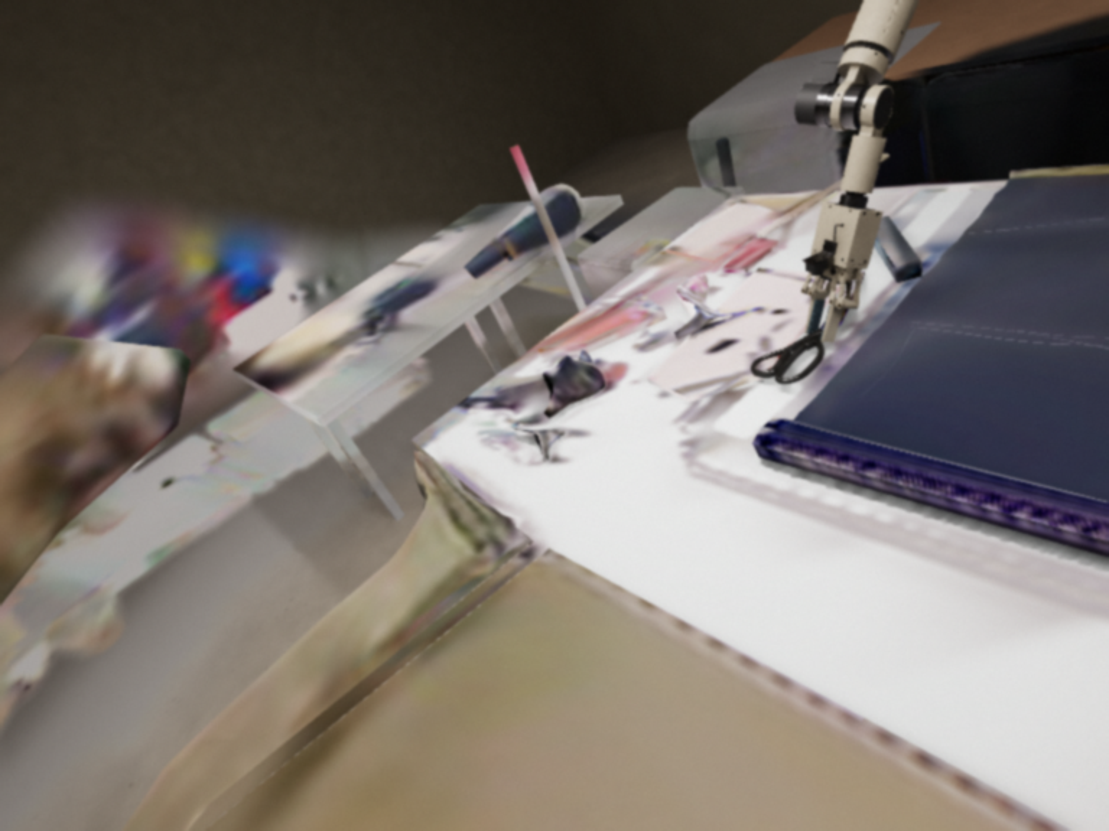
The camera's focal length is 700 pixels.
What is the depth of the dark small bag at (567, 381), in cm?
128.3
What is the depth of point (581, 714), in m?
0.719
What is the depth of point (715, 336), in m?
1.208
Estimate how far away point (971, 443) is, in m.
0.785
